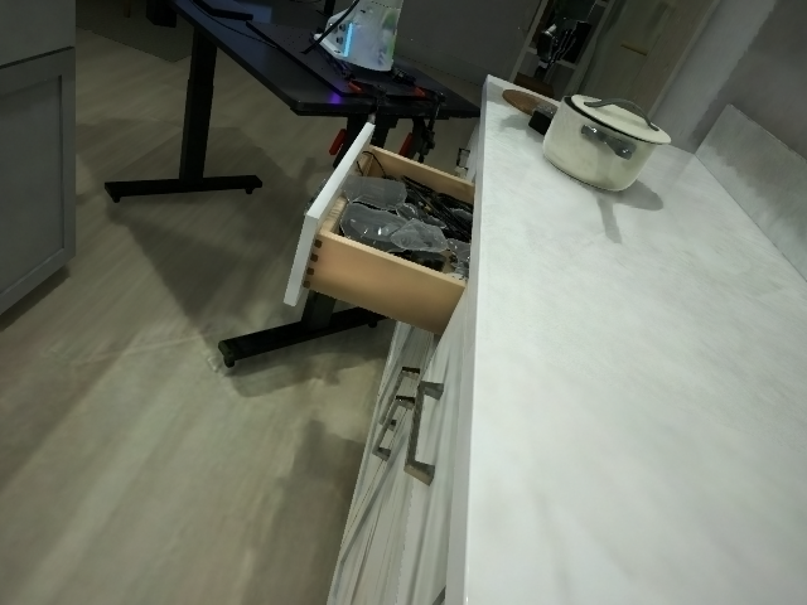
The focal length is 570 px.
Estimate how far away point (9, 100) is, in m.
1.268
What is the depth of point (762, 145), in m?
1.327
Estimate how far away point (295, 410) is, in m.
1.666
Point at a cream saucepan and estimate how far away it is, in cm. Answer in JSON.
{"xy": [571, 136], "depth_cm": 104.5}
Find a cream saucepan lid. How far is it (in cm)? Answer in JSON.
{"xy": [624, 120], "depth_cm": 107.6}
